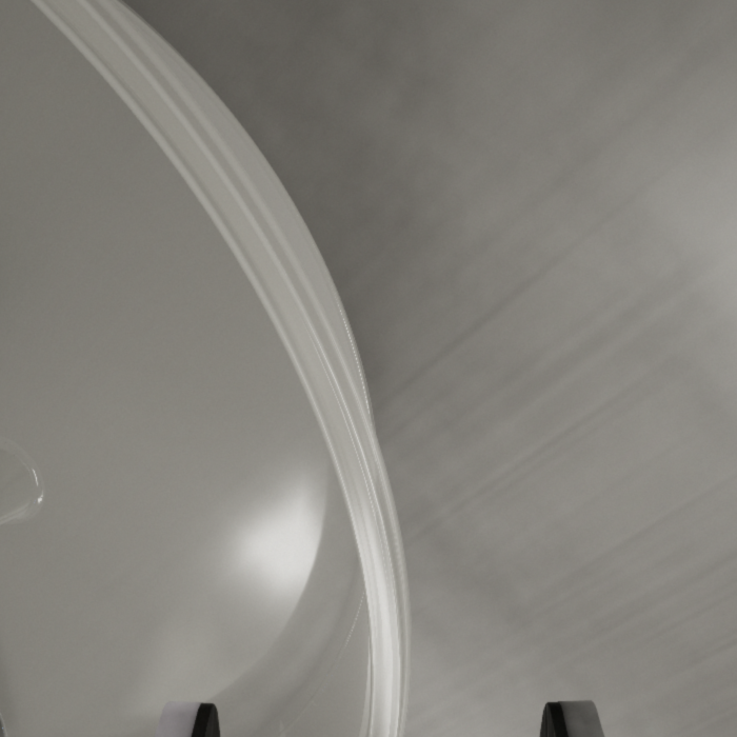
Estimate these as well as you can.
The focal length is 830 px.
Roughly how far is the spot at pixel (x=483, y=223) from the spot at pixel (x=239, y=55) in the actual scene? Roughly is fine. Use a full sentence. Measured point to point, the spot at pixel (x=483, y=223) and the spot at pixel (x=239, y=55) are 2 inches apart.
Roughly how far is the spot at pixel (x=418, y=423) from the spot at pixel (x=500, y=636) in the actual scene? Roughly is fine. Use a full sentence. Measured point to point, the spot at pixel (x=418, y=423) and the spot at pixel (x=500, y=636) are 2 inches apart.
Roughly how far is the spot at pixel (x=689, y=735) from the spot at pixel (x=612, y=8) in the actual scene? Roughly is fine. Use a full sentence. Measured point to point, the spot at pixel (x=689, y=735) and the spot at pixel (x=612, y=8) are 6 inches apart.
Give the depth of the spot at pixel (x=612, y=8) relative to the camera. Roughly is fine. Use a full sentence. The distance from the camera to the spot at pixel (x=612, y=8) is 5 inches.
